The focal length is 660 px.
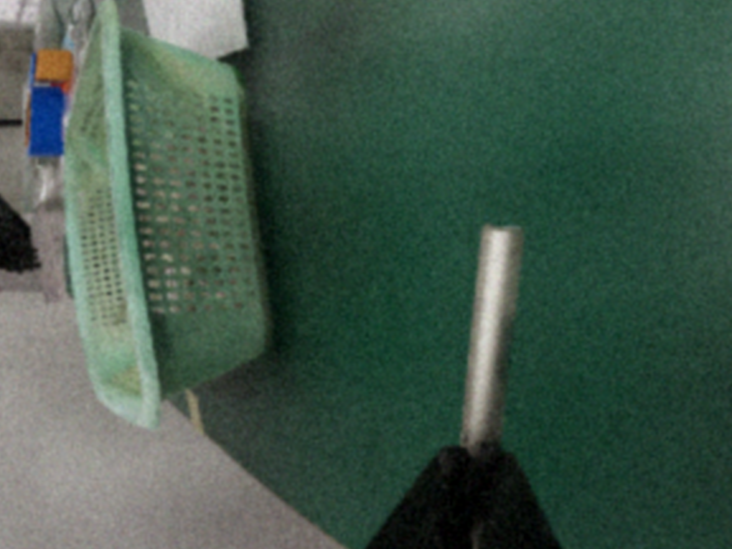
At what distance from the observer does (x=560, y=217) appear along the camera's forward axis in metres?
0.185

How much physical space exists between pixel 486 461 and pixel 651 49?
12.2 cm

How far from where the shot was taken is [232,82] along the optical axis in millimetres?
350

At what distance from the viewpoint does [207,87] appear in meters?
0.338

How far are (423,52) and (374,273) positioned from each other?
9.1 centimetres

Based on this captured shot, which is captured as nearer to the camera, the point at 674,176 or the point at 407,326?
the point at 674,176

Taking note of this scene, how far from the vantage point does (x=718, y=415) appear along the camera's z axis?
14.9cm

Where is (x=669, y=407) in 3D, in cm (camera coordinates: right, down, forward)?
(7.9, 3.8, 16.2)

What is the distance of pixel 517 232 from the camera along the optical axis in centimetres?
9.0

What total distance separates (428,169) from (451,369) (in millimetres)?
73

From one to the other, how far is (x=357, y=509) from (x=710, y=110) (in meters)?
0.249

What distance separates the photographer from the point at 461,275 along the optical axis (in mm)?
225

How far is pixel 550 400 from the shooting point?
0.198 m

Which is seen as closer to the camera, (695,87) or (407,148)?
(695,87)

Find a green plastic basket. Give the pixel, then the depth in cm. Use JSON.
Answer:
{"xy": [141, 349], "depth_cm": 28.3}

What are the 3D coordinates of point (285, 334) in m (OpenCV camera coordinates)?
(-0.043, 0.032, 0.349)

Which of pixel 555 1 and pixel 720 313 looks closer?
pixel 720 313

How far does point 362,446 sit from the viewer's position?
0.980ft
